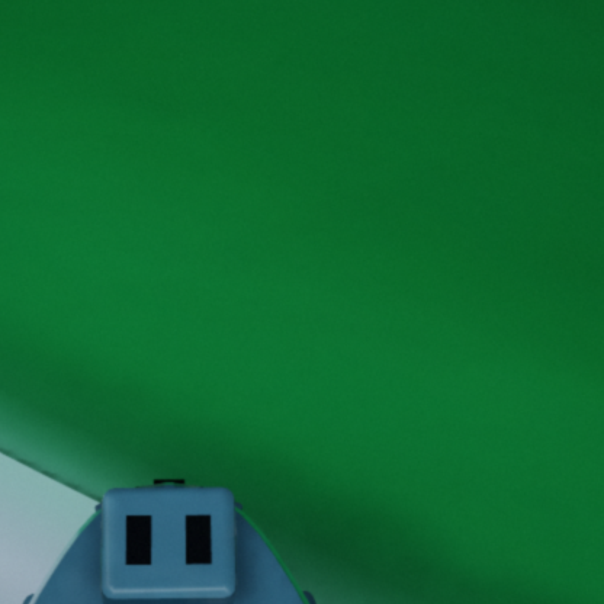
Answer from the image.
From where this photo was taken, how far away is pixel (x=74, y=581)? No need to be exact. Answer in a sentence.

I'd estimate 15 centimeters.

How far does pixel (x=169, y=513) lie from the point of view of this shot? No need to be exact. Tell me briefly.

15 centimeters or so.

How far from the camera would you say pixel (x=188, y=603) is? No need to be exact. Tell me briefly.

14 centimeters or so.

